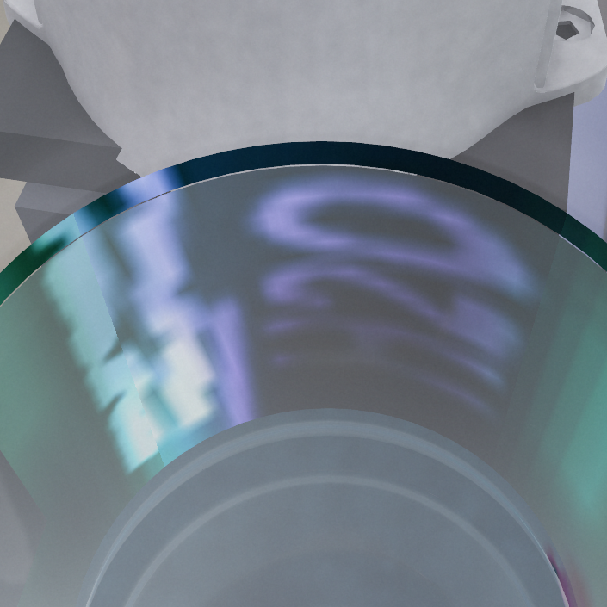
How far from the camera would you say the point at x=546, y=221 is? (Unit: millimeters)
The camera is 85 mm from the point at x=546, y=221.
How far from the camera would you say the point at x=557, y=222 is? (Unit: millimeters)
The camera is 84 mm from the point at x=557, y=222.
How far from the camera would you say the point at x=294, y=158 is? (Unit: millimeters)
The camera is 90 mm from the point at x=294, y=158.
